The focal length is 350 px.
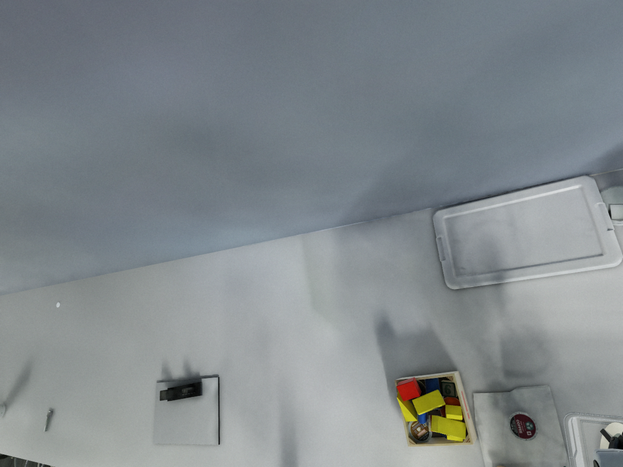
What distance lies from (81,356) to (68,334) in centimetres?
16.3

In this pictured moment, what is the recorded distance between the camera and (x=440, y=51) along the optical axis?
0.424 metres

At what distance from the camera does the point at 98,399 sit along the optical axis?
1.373 metres

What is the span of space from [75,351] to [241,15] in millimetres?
1668

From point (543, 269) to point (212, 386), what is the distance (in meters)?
0.969

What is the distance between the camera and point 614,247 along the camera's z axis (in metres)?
0.695

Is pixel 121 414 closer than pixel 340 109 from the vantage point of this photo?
No

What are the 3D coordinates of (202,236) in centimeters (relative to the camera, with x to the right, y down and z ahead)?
(-33.5, 0.8, 108.0)

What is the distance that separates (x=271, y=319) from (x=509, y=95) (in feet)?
2.731

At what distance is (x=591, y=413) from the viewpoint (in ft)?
2.176

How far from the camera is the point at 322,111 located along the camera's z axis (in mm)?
524

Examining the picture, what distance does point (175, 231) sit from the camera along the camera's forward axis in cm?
103.3

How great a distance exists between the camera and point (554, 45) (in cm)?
42.0

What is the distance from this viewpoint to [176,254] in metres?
1.272

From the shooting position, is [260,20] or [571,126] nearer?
[260,20]

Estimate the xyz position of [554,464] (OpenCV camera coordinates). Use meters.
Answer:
(0.462, 0.439, 0.669)
